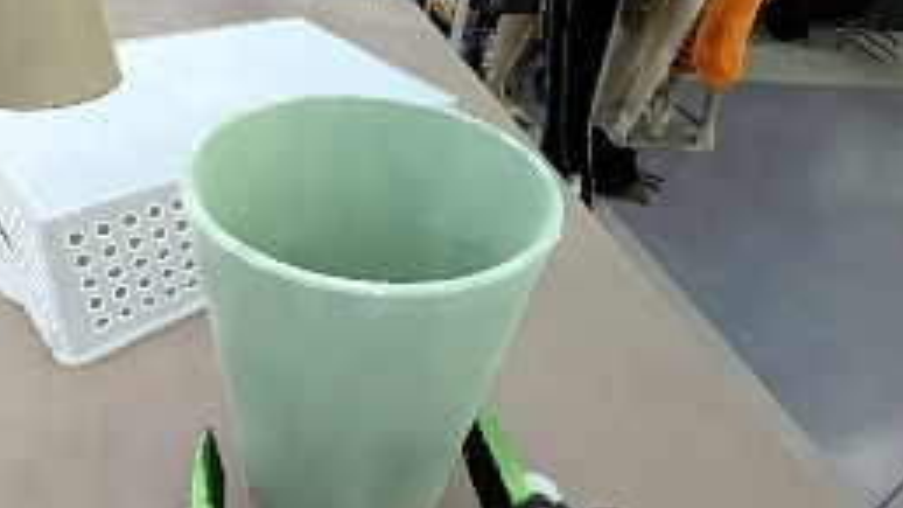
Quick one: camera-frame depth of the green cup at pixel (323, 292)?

Judging by eye, the green cup at pixel (323, 292) is 10.1 cm from the camera.

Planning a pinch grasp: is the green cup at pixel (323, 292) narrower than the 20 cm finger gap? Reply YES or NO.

YES

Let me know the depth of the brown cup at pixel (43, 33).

The camera is separated from the brown cup at pixel (43, 33) by 29.1 cm.

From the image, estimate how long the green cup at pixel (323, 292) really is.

Judging from the image, the green cup at pixel (323, 292) is about 12.2 cm long.

